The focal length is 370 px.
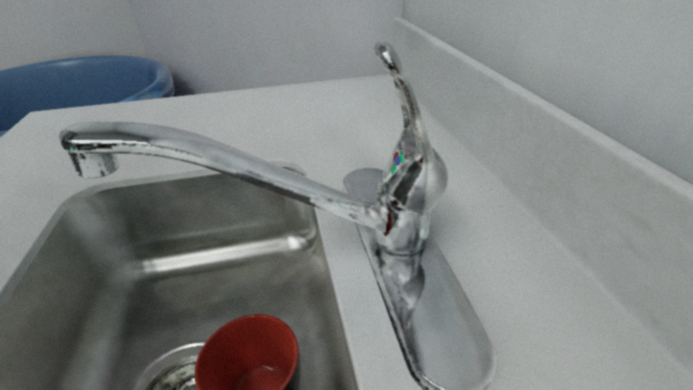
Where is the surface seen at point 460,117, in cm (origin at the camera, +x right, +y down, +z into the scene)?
(14.5, -9.8, 46.4)

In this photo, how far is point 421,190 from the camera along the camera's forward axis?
24.7 cm

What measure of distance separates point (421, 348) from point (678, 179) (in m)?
0.193

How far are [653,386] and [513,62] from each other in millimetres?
291

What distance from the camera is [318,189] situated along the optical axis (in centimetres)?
25.5

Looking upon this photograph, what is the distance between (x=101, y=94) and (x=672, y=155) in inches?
51.92

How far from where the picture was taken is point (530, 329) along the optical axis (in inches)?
10.19

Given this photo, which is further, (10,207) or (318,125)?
(318,125)

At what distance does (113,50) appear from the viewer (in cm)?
109.4

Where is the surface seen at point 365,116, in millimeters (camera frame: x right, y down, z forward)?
(29, -118, 551)

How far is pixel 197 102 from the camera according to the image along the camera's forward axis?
0.614 meters

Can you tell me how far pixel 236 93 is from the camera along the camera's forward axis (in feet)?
2.109

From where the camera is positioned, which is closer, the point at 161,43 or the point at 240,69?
the point at 240,69

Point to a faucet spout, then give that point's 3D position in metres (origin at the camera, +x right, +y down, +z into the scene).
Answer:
(94, 143), at (-0.134, -0.028, 0.194)

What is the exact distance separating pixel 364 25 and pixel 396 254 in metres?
0.540

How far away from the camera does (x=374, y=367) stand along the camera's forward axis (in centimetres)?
23.9

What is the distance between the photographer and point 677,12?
219 millimetres

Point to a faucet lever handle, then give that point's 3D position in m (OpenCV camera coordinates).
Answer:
(410, 173), at (0.042, -0.014, 0.241)

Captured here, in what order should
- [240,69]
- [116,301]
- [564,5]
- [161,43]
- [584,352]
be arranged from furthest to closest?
[161,43], [240,69], [116,301], [564,5], [584,352]
